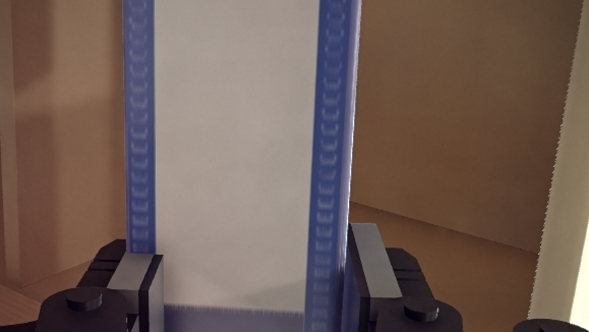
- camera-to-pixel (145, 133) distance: 127 millimetres
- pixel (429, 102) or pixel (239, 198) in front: Pixel (239, 198)
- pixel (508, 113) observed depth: 739 millimetres
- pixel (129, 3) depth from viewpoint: 121 millimetres
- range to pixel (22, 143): 582 millimetres
